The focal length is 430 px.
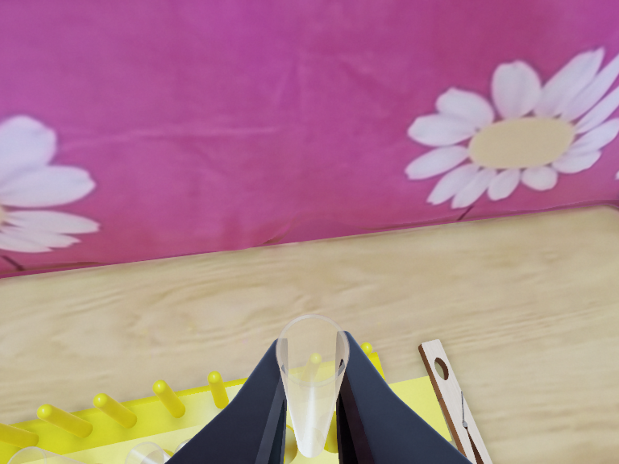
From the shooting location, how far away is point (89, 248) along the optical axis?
32.6 cm

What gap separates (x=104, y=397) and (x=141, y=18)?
20.7 cm

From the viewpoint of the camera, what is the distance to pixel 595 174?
15.97 inches

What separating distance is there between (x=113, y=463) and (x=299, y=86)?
23.5cm

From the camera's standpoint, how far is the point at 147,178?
0.914ft

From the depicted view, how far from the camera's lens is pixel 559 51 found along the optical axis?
251mm

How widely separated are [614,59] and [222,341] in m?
0.342

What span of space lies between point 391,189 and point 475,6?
16.7cm

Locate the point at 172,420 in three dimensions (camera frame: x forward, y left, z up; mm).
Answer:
(312, 101, -139)

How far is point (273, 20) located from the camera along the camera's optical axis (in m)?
0.218

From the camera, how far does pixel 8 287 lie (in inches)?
14.24

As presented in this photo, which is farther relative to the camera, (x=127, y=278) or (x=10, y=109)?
(x=127, y=278)

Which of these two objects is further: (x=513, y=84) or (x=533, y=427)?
(x=533, y=427)

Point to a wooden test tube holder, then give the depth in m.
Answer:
(471, 445), 0.321 m

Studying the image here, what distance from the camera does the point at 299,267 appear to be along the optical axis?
15.81 inches

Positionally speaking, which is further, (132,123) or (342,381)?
(132,123)

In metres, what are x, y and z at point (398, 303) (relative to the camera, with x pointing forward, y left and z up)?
(0.392, -0.082, -0.066)

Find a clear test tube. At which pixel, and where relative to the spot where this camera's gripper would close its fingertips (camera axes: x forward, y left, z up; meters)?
[303,348], offset (-0.014, 0.002, 0.005)

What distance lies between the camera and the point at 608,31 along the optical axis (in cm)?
24.3
